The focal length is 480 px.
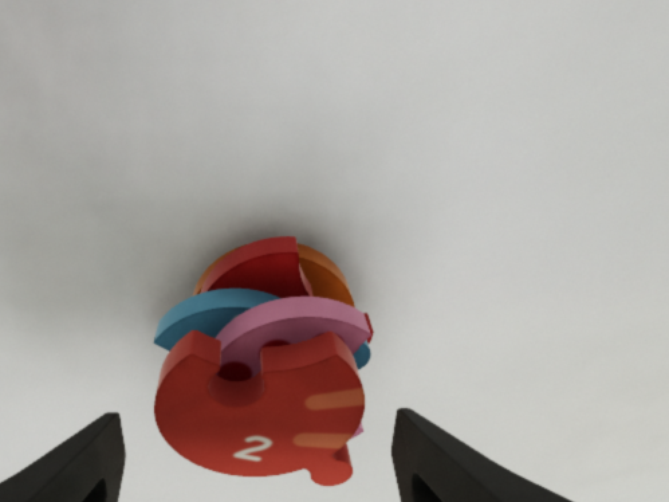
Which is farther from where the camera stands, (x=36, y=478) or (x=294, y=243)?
(x=294, y=243)

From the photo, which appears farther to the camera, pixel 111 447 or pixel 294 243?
pixel 294 243

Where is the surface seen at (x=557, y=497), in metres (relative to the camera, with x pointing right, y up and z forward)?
(0.031, -0.037, 0.072)

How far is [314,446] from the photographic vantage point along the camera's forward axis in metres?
0.116

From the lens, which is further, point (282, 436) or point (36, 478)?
point (282, 436)

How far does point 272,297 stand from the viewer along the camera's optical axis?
121 millimetres

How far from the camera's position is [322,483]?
12.5 cm

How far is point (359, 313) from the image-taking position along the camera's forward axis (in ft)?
0.387

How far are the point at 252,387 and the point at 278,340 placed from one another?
0.51 inches

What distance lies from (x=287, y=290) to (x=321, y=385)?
0.028 metres

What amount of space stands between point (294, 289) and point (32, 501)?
0.245ft

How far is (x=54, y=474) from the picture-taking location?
6.8cm

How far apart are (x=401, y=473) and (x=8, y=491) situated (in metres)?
0.080

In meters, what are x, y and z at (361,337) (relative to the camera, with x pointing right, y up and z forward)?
(0.005, -0.022, 0.113)

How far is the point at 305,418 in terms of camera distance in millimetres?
110

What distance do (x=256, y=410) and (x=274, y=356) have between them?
1.4 centimetres

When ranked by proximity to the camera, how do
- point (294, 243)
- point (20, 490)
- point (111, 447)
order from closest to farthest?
1. point (20, 490)
2. point (111, 447)
3. point (294, 243)

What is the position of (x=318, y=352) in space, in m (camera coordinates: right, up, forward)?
(-0.005, -0.024, 0.104)

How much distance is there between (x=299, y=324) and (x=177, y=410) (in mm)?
34

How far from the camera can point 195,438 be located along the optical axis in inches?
4.25

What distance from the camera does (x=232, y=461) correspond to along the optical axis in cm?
11.4

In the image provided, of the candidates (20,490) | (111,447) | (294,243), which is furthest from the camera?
(294,243)

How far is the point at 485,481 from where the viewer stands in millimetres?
75
